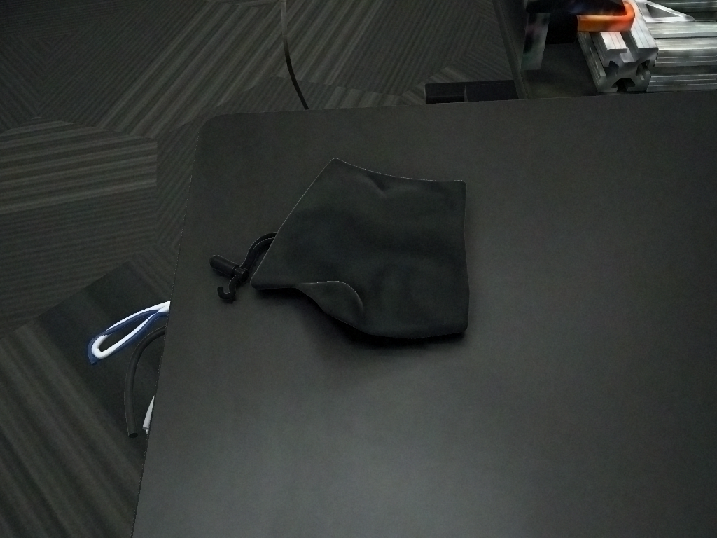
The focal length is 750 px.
Where along the depth axis is the black drawstring bag at pixel (352,216), counting from the camera? In cm, please. Leave out the unit. Answer: 42.0
From the camera, how far is the spot at (489,522)? In cm, please. Leave out the unit. Answer: 32.5
Depth to the spot at (440,467), please. In cm, please. Leave out the unit. Answer: 34.3
90 cm — is the spot at (183,315) closer than that to the camera? Answer: yes
Hey, which is nearer the camera, the spot at (647,438) or the spot at (694,43)? Answer: spot at (647,438)
How far into the scene is the spot at (634,401), counting from the camera? In cm, please. Leave out the unit. Answer: 36.2
